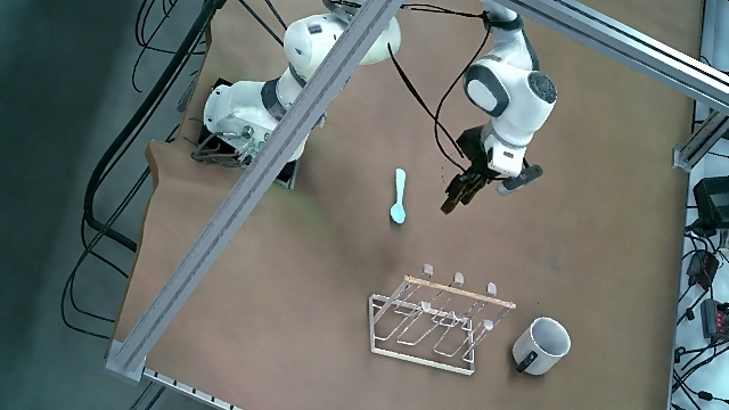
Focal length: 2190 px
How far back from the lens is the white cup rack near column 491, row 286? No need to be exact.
4.4 m
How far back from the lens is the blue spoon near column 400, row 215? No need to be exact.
4.6 m
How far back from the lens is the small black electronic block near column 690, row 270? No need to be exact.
4.9 m
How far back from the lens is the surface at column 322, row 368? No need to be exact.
4.3 m
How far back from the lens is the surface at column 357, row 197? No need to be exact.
4.6 m
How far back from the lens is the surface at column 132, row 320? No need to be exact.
4.1 m
